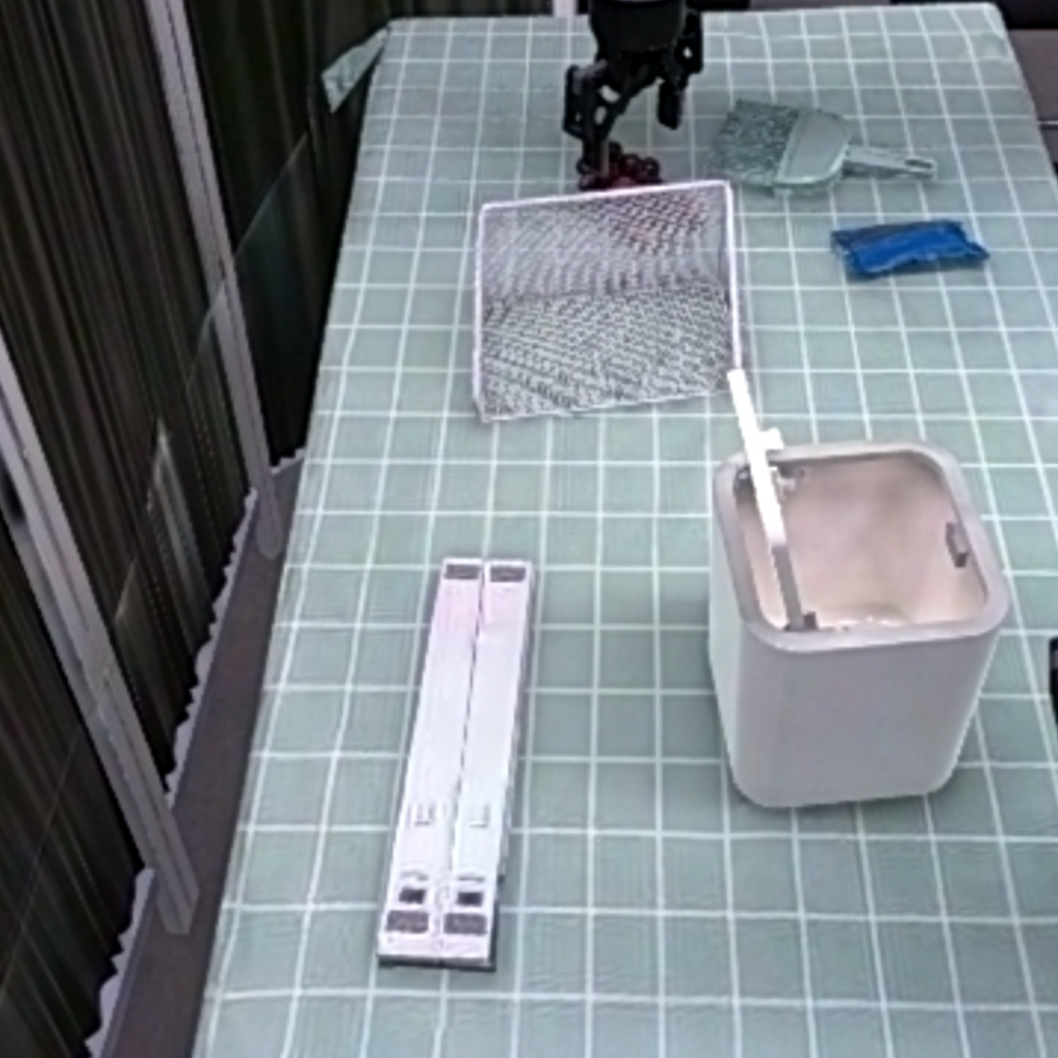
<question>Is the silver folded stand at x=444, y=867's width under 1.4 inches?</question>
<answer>No</answer>
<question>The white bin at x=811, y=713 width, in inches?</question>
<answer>About 6.5 inches</answer>
